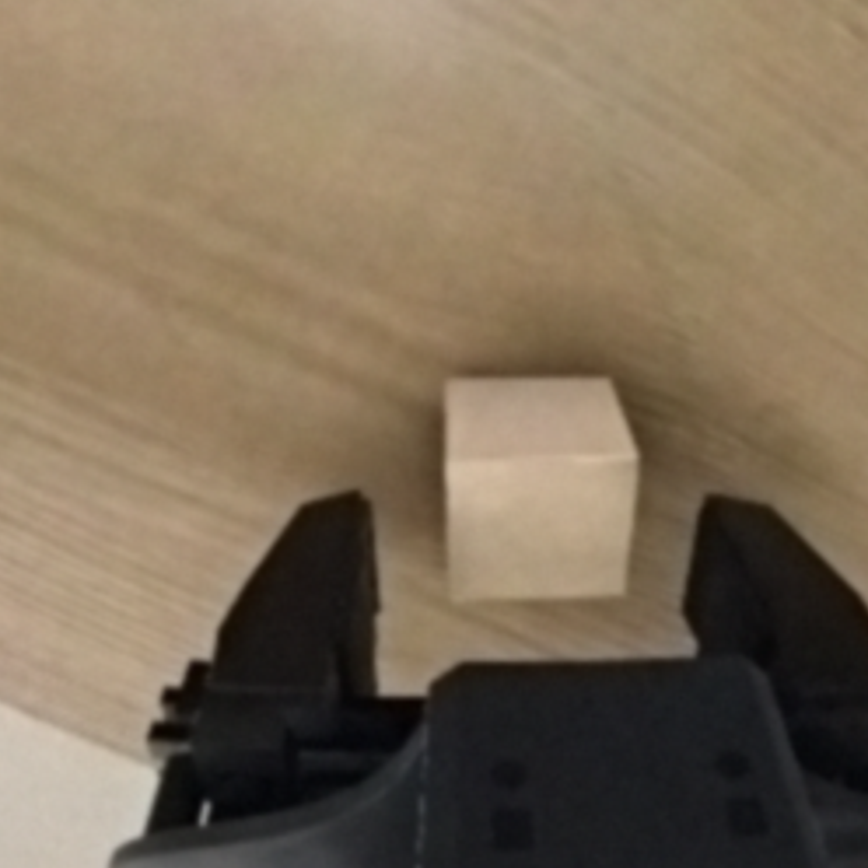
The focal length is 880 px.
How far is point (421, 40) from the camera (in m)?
0.129
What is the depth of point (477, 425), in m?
0.143
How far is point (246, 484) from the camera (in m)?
0.173
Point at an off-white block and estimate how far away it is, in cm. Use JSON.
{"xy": [568, 460], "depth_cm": 13.5}
